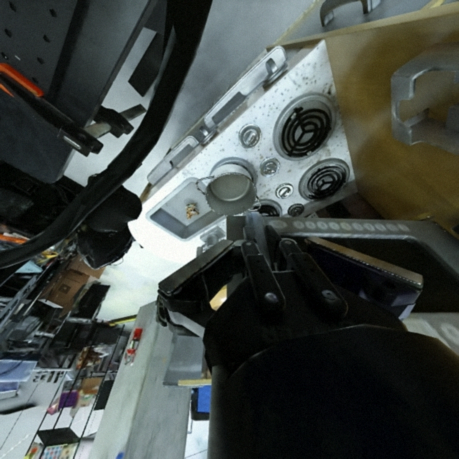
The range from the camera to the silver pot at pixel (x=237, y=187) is 45 cm.
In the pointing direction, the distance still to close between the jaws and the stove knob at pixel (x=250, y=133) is 26 cm.
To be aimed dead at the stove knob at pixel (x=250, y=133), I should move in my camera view up.
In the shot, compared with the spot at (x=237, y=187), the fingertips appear lower.
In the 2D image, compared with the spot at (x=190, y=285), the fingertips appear higher.
